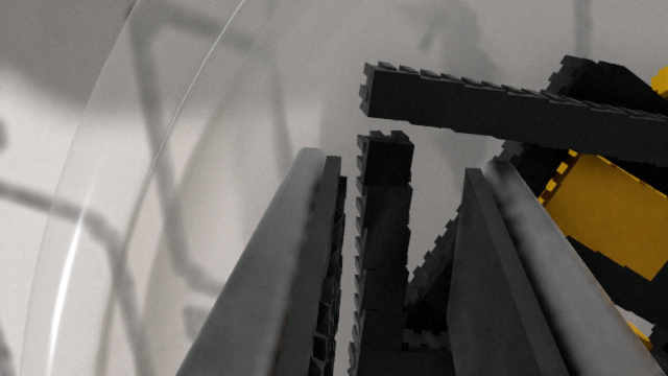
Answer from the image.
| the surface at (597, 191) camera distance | 9.8cm |
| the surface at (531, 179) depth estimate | 9.8cm |
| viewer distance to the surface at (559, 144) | 9.1cm |
